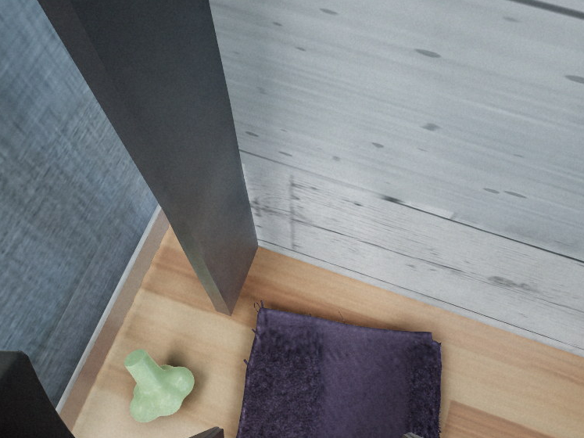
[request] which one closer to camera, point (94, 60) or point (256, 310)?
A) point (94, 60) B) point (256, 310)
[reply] A
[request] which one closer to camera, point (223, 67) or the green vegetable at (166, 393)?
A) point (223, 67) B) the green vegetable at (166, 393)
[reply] A
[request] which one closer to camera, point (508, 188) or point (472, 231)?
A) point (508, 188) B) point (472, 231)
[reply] A
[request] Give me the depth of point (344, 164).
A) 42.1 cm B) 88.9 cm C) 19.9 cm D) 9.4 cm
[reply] C
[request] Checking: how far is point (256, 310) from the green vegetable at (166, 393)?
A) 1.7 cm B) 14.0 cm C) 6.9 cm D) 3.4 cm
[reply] C
